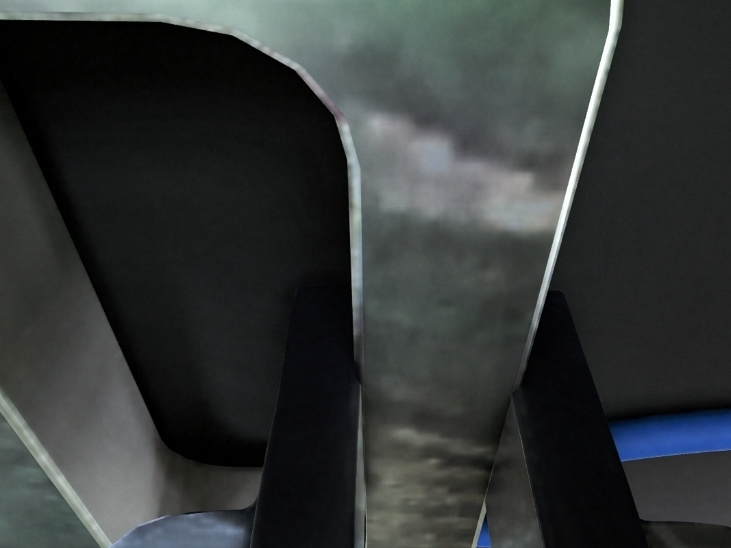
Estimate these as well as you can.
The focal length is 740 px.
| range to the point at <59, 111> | 71 mm |
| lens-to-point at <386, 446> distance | 68 mm |
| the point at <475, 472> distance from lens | 72 mm |
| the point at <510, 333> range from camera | 55 mm |
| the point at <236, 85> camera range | 69 mm |
